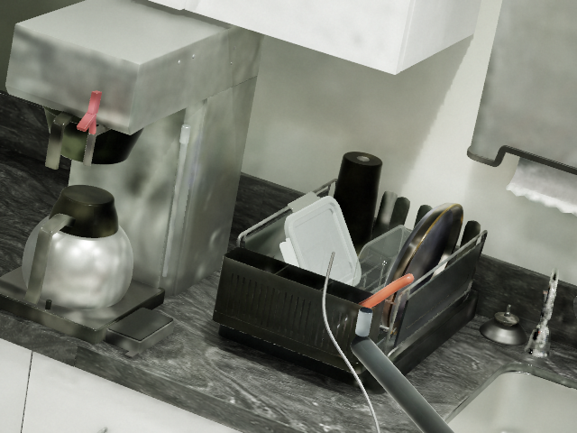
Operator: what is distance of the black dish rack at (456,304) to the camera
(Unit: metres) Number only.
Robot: 3.49
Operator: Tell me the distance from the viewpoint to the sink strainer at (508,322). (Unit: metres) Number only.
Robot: 3.40
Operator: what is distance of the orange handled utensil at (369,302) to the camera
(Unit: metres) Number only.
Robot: 3.08
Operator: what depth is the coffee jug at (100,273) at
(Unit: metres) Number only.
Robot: 3.17
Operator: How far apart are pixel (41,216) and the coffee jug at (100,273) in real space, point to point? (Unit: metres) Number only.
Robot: 0.43
